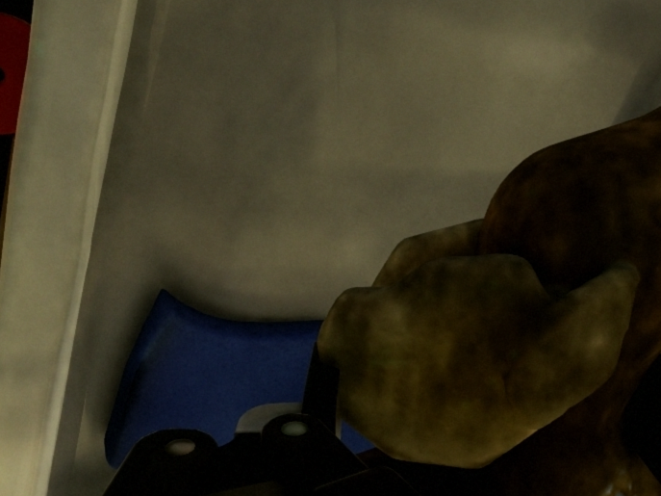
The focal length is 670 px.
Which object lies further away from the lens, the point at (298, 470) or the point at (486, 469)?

the point at (486, 469)

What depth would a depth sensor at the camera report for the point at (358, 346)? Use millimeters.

140 millimeters

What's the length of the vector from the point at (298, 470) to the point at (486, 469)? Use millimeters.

61 millimeters

